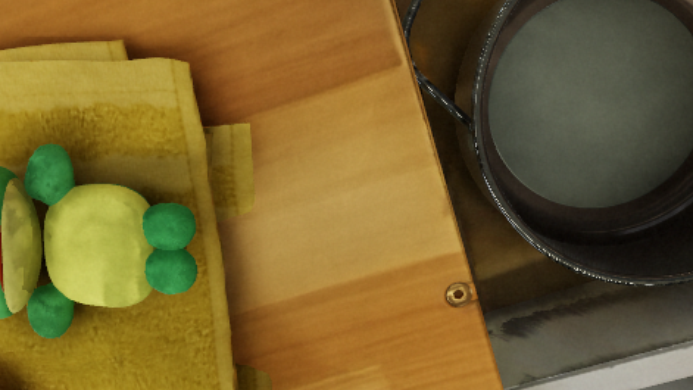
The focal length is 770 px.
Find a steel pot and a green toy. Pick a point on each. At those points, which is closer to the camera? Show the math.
Steel pot: at (677, 49), depth ~ 30.7 cm
Green toy: at (109, 265), depth ~ 21.4 cm
Compare the depths: 21.4 < 30.7
Answer: green toy
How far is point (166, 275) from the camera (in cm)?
21.2
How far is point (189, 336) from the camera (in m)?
0.241
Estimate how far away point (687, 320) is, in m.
0.279
